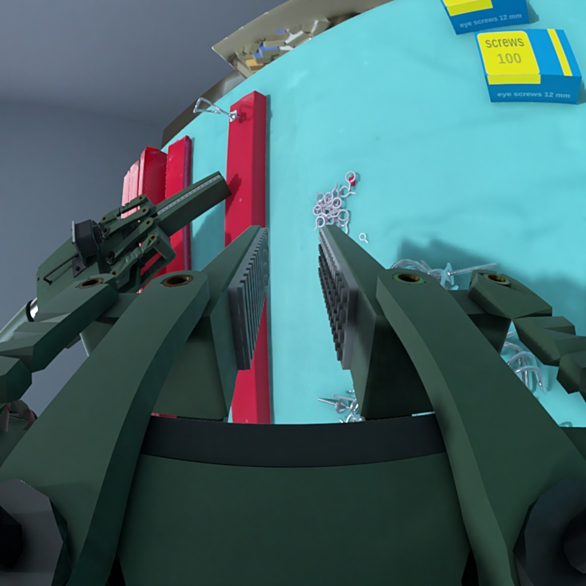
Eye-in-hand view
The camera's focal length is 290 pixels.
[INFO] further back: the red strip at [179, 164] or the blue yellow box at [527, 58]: The red strip
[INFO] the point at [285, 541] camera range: 1.5 centimetres
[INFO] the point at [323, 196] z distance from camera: 21.2 centimetres
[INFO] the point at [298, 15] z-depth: 35.7 centimetres
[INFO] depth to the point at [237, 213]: 25.8 centimetres
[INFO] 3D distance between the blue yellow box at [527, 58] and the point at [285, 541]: 20.4 centimetres
